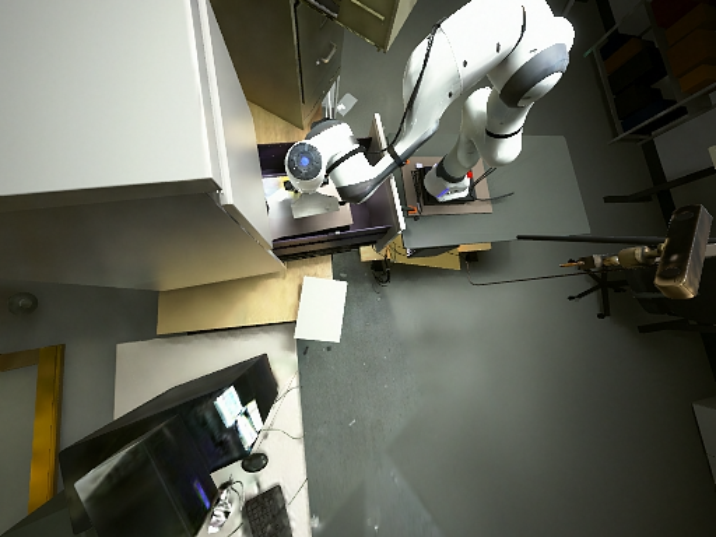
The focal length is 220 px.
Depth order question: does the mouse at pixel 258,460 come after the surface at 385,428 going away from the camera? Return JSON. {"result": false}
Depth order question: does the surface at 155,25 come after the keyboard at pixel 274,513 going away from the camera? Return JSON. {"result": false}
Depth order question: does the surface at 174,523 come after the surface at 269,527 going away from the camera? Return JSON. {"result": false}
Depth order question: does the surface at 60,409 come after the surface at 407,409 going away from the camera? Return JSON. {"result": false}
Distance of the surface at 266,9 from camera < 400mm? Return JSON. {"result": false}
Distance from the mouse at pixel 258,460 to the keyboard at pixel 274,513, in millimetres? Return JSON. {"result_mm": 232}
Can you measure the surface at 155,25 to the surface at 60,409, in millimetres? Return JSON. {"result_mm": 1186}
